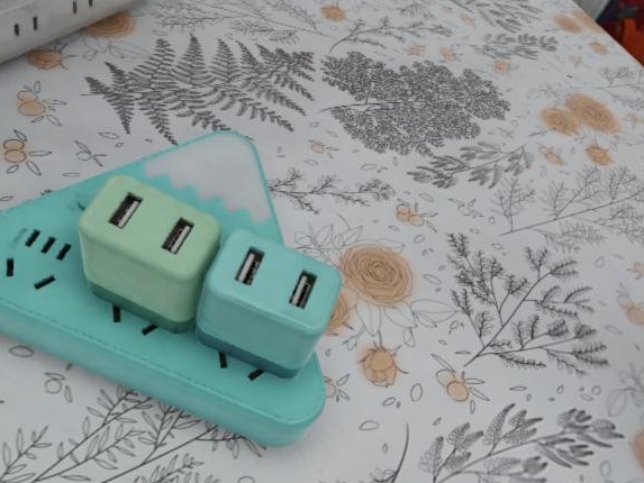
### The point at 44,308 is further than the teal plug located at 287,307 by how much?
28 millimeters.

### I'm wondering how far the teal plug located at 287,307 is from the green plug located at 137,242.
49 millimeters.

### Order the green plug located at 137,242 and the point at 216,91 by distance to the camera: which is closest?
The green plug located at 137,242.

### What's the distance to the point at 496,35 from the camera position?
541 millimeters.

### Estimate how far from the lens the point at 592,85 is.
532 millimeters.

